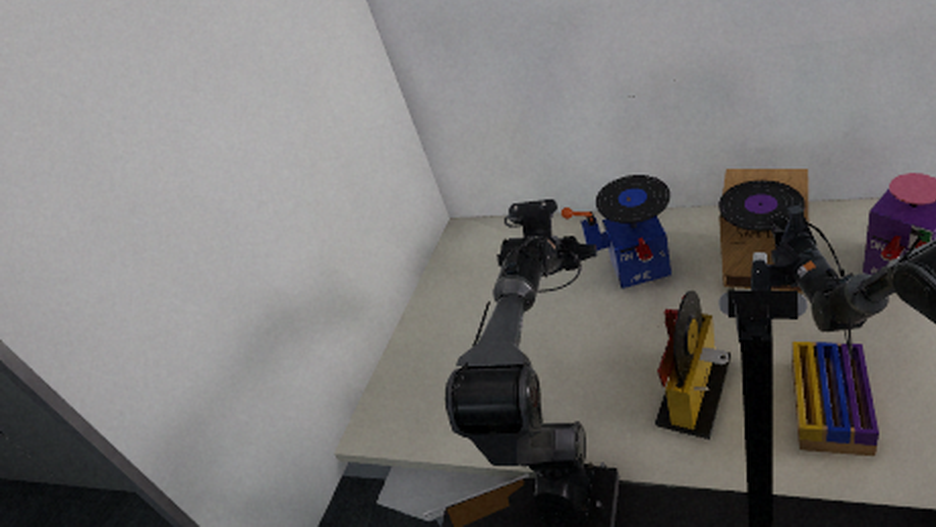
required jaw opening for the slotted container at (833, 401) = 4.5 inches
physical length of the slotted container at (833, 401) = 7.1 inches
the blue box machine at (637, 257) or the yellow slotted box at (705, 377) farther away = the blue box machine
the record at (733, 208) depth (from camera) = 48.7 inches
